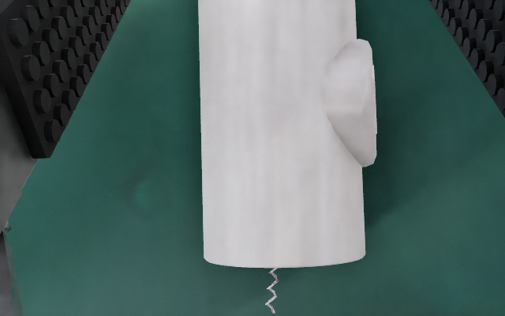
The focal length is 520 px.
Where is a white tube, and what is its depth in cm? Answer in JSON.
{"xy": [256, 151], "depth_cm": 12.9}
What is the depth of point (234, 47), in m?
0.133
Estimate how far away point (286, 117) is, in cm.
12.8
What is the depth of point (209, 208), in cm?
13.9
